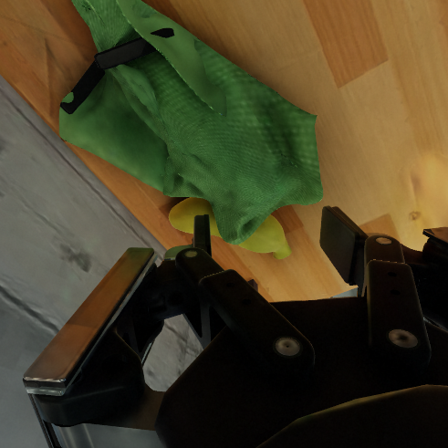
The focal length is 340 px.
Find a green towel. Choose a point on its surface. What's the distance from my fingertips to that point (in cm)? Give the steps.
Where the fingertips would meet: at (264, 224), depth ≈ 17.4 cm
Green towel: at (168, 106), depth ≈ 19.4 cm
Forward = object depth - fingertip depth = 19.4 - 17.4 = 2.0 cm
Right of the fingertips ≈ -5.1 cm
Down from the fingertips ≈ -6.7 cm
Straight-line distance = sqrt(forward^2 + right^2 + down^2) = sqrt(2.0^2 + (-5.1)^2 + (-6.7)^2) = 8.7 cm
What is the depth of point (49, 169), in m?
0.216
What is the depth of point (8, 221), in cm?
17.5
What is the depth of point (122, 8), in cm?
17.1
